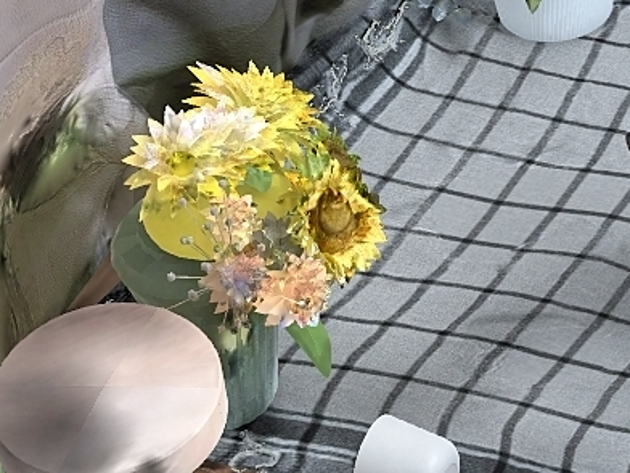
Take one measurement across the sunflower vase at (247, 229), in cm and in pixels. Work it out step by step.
Actual span ≈ 24.2 cm
Opposite edges: (165, 108), (330, 350)
Span in pixels = sqrt((330 - 165)^2 + (350 - 108)^2) = 293 px
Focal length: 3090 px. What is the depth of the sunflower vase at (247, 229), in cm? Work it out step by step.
Distance = focal length * actual span / span in pixels = 3090 * 24.2 / 293 = 255.2 cm
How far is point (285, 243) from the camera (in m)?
2.416
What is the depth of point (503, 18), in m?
2.967
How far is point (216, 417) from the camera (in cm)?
217.9
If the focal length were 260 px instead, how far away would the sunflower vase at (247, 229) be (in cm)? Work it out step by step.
Distance = focal length * actual span / span in pixels = 260 * 24.2 / 293 = 21.5 cm
